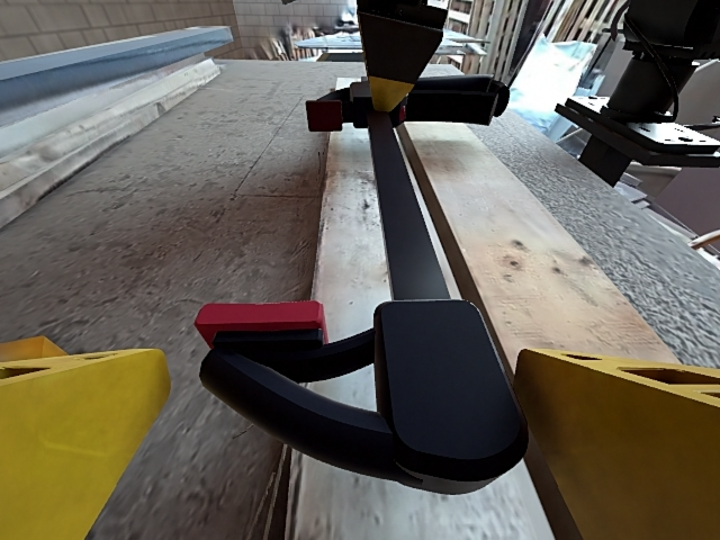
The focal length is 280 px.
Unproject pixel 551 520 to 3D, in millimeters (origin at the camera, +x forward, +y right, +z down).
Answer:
(97, 66, 86)

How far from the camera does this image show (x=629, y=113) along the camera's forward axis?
34.6 cm

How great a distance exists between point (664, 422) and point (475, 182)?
0.23 metres

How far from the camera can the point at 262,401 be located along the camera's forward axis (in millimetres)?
65

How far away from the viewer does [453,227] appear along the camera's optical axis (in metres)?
0.20

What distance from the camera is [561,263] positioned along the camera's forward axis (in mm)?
170

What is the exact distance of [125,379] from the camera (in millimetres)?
63

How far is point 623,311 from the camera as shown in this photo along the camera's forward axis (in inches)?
5.69

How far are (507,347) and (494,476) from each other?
84mm

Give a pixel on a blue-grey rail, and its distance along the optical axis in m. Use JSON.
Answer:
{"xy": [149, 53], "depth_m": 0.425}

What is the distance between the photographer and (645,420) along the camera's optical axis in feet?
0.14

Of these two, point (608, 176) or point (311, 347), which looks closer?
point (311, 347)

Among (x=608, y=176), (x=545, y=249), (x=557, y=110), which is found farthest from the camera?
(x=557, y=110)

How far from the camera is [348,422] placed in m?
0.06

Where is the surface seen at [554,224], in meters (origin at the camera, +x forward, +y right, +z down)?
(0.200, 0.137, -0.032)

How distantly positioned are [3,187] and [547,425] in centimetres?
38.5

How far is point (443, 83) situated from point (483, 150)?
0.08m

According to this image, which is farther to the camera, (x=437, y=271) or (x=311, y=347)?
(x=437, y=271)

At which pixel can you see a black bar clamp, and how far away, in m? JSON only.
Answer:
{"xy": [435, 447], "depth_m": 0.057}
